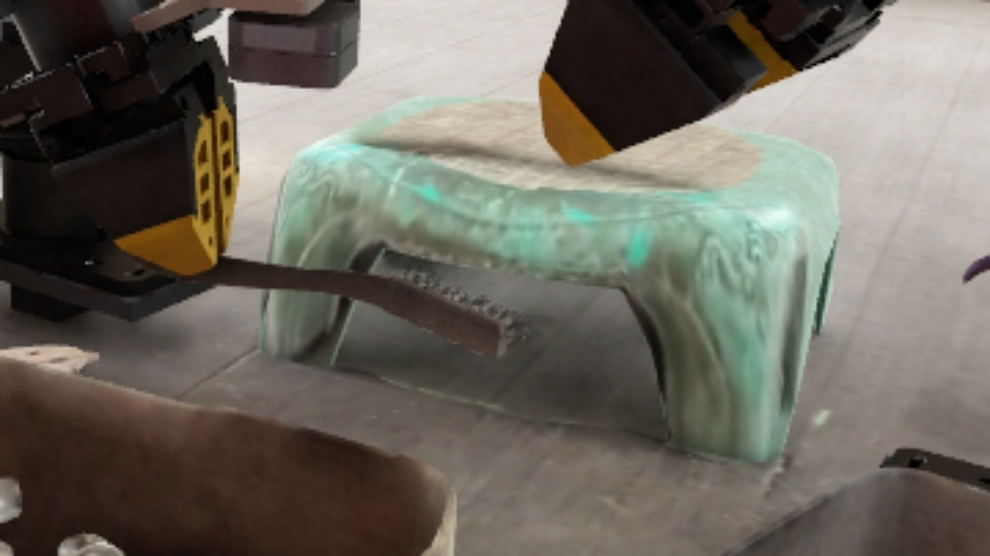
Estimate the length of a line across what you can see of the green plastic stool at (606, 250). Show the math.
Real span ≈ 31.0 cm
Edges: (302, 151), (824, 321)
Span in pixels = sqrt((824 - 302)^2 + (321 - 151)^2) = 549 px
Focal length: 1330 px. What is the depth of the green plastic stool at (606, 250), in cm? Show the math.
Depth = focal length * real span / span in pixels = 1330 * 31.0 / 549 = 75.1 cm
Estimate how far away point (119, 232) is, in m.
0.515
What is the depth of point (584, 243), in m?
0.706
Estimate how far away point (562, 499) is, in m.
0.666
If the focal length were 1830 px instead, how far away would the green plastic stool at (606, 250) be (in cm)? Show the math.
Depth = focal length * real span / span in pixels = 1830 * 31.0 / 549 = 103.3 cm
